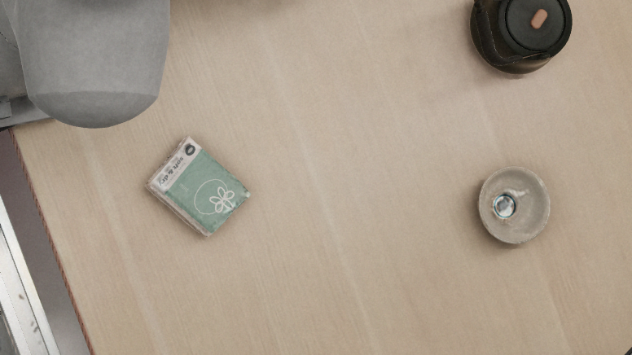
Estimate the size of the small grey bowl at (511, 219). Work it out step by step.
True span: about 7.4 cm
Opposite edges: (487, 178), (541, 232)
Span in the image = sqrt((541 - 487)^2 + (232 - 178)^2) = 76 px
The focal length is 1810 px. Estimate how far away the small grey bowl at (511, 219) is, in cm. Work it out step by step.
Depth = focal length * true span / span in the image = 1810 * 7.4 / 76 = 176.2 cm
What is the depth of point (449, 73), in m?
1.786
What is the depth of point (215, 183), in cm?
167.0
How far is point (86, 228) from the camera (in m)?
1.644
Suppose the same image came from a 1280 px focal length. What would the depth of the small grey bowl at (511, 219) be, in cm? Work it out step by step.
Depth = focal length * true span / span in the image = 1280 * 7.4 / 76 = 124.6 cm
